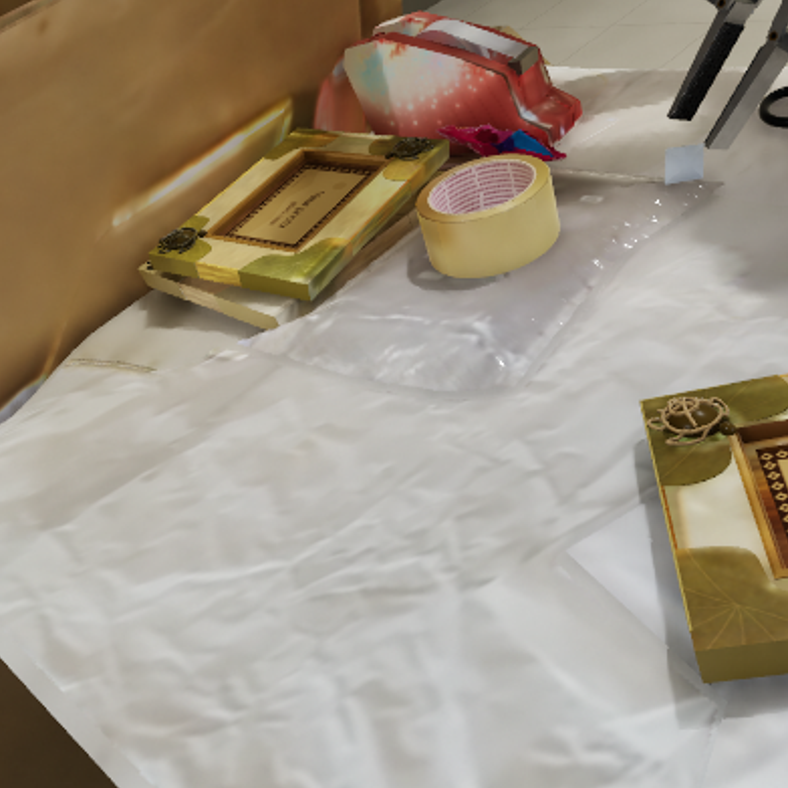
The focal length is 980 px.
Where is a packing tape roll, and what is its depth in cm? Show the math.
Position in the image: (474, 222)
Edges: (423, 233), (555, 199)
Size in pixels = sqrt((555 - 423)**2 + (233 - 199)**2) = 136 px
True size ~ 9.4 cm
Depth = focal length * true size / size in pixels = 980 * 9.4 / 136 = 67.7 cm
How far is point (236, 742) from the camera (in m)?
0.446
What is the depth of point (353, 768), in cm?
41.9
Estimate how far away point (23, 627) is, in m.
0.553
